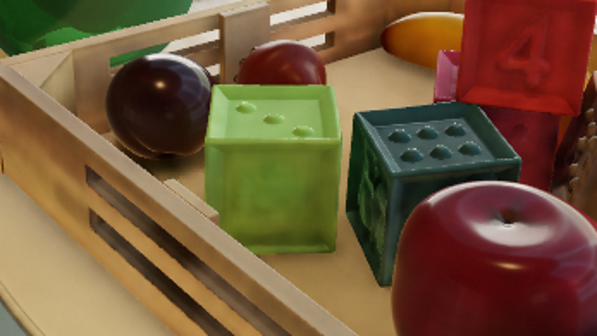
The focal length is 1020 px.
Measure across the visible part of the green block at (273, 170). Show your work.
True span ≈ 7.3 cm
Edges: (273, 86), (273, 254)
Span in pixels = 254 − 86 = 168 px
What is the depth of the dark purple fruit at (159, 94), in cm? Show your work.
True span ≈ 5.0 cm
Edges: (147, 158), (167, 53)
Span in pixels = √((167 − 147)² + (158 − 53)²) = 107 px
Distance = focal length × true span / span in pixels = 1020 × 5.0 / 107 = 47.7 cm
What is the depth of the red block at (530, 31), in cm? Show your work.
True span ≈ 5.3 cm
Edges: (463, 24), (591, 39)
Span in pixels = √((591 − 463)² + (39 − 24)²) = 129 px
Distance = focal length × true span / span in pixels = 1020 × 5.3 / 129 = 41.9 cm
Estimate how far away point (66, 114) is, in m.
0.421
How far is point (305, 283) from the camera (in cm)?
40.6
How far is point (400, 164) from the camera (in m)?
0.396
